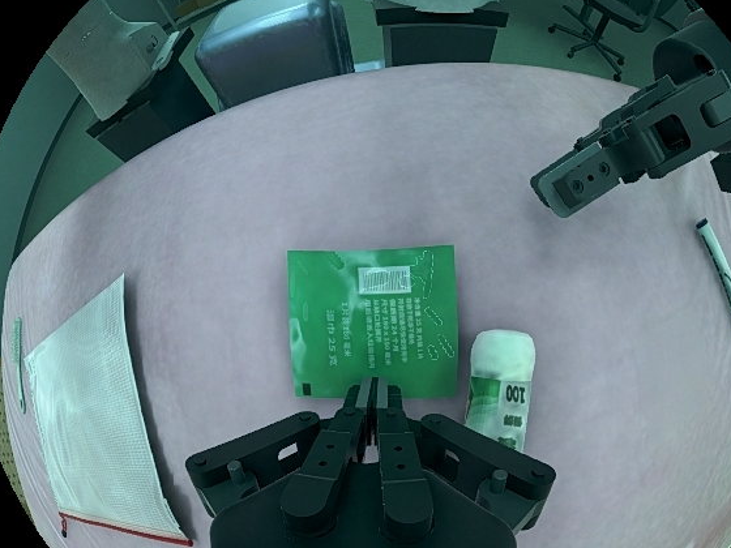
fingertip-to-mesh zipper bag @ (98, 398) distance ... 0.277 m
